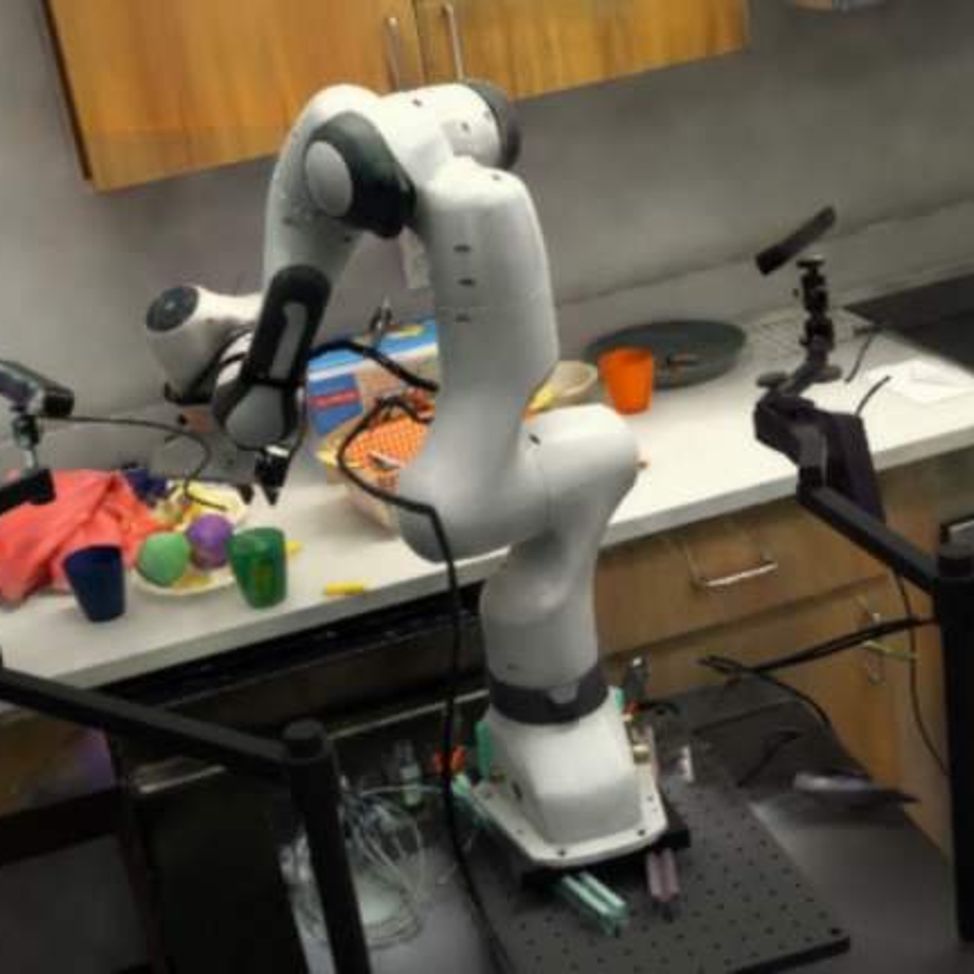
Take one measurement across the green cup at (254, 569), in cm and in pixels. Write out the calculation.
Real span ≈ 10.5 cm
Edge pixels: (254, 527), (254, 608)
Apparent span = 608 - 527 = 81 px
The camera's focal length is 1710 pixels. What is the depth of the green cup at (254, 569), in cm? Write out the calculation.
Depth = focal length × real span / apparent span = 1710 × 10.5 / 81 = 221.7 cm
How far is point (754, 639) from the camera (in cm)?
230.6
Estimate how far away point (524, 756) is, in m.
1.659
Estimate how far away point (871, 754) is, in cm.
241.7
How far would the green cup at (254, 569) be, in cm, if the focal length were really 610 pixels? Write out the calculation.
Depth = focal length × real span / apparent span = 610 × 10.5 / 81 = 79.1 cm
